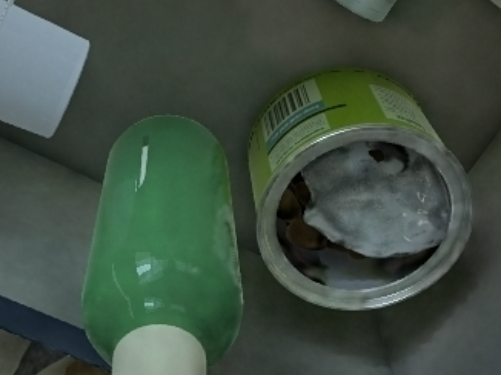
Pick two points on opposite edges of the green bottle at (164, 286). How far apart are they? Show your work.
Real span: about 4.5 cm
Endpoints: (83, 286), (240, 286)
Span in pixels = 240 - 83 = 157 px
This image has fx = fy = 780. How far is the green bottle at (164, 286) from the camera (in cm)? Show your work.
Depth = focal length * real span / span in pixels = 780 * 4.5 / 157 = 22.4 cm
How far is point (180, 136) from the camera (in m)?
0.283
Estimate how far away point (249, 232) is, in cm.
37.8
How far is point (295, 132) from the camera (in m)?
0.304
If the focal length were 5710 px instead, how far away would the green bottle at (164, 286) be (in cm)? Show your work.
Depth = focal length * real span / span in pixels = 5710 * 4.5 / 157 = 163.7 cm
